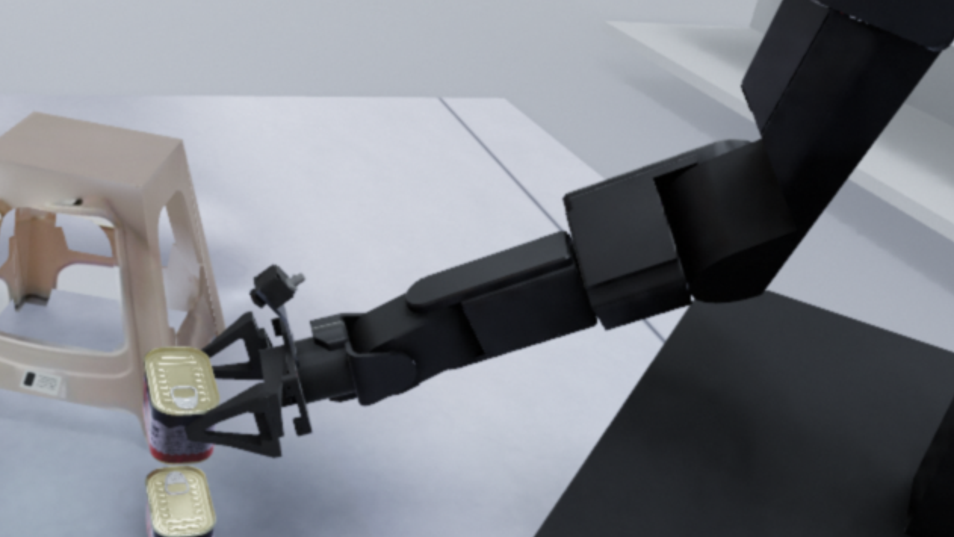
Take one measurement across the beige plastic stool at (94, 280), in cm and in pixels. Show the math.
True span ≈ 30.3 cm
Edge pixels: (74, 403), (119, 127)
Span in the image = √((119 − 74)² + (403 − 127)²) = 280 px
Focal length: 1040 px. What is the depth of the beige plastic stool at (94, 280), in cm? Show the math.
Depth = focal length × true span / span in the image = 1040 × 30.3 / 280 = 112.5 cm
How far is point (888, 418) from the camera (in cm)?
90.9
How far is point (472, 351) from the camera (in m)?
0.916
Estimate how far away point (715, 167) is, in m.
0.827
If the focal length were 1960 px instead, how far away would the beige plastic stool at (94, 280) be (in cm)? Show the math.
Depth = focal length × true span / span in the image = 1960 × 30.3 / 280 = 212.1 cm
